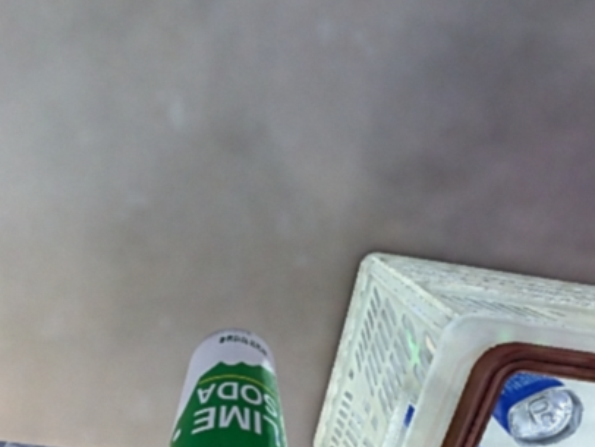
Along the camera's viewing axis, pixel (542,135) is 396 mm out.
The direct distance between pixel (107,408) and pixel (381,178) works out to 395 mm.
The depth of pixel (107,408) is 371 mm.
